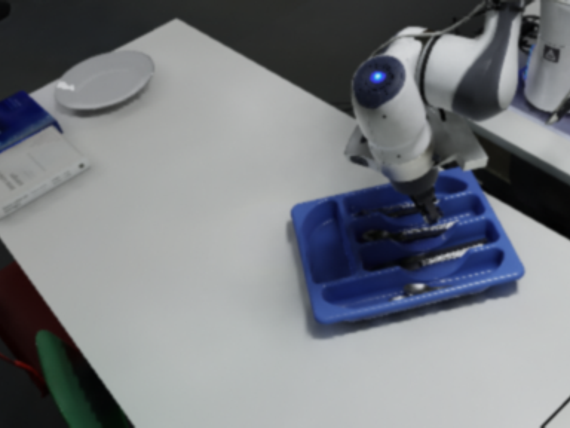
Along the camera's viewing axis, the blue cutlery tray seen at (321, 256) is 1.24m out.
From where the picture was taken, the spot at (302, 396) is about 1.05m away.
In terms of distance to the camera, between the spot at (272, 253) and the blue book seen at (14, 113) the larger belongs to the blue book seen at (14, 113).
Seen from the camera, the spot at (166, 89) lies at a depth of 1.75m.
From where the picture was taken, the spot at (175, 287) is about 1.26m away.
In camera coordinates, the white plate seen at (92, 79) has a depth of 1.84m.
